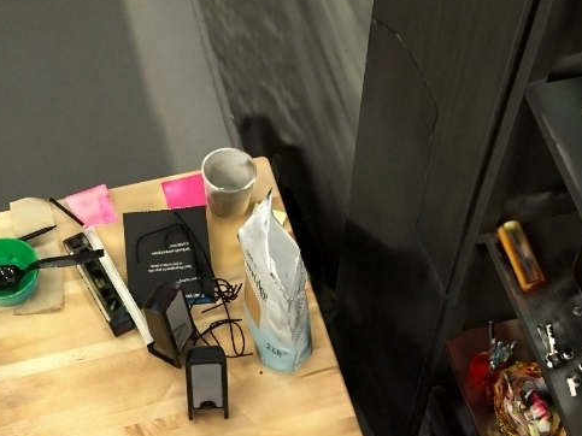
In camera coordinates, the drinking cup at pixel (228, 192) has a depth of 2.03 m.
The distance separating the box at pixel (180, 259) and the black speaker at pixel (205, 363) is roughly 0.31 m.
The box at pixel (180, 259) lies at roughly 2.05 m from the camera.
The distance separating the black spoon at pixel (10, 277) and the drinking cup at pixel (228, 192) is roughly 0.40 m.
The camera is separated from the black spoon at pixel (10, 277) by 2.03 m.
